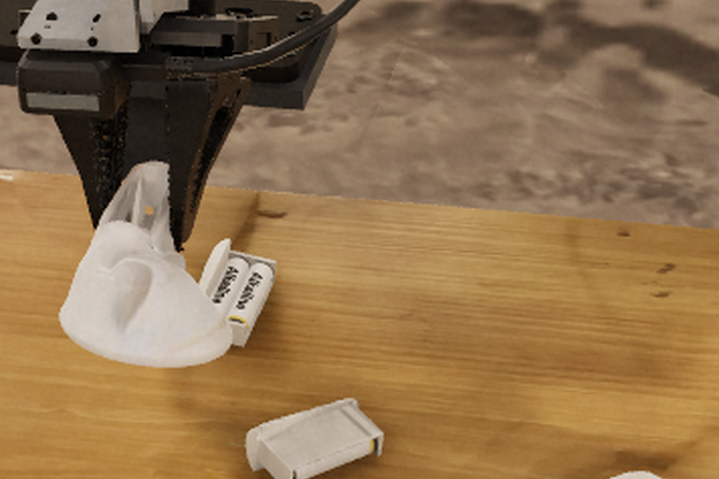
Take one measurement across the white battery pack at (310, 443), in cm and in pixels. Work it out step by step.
Actual size ~ 5.6 cm
Endpoints: (251, 466), (370, 420)
Size in pixels = sqrt((370 - 251)**2 + (466 - 420)**2) = 128 px
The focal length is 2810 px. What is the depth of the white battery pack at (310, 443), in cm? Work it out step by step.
Depth = focal length * actual size / size in pixels = 2810 * 5.6 / 128 = 122.9 cm
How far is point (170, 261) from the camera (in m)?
1.205
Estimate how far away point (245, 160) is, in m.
1.803
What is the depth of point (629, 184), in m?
1.746
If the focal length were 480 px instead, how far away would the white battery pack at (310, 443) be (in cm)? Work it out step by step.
Depth = focal length * actual size / size in pixels = 480 * 5.6 / 128 = 21.0 cm
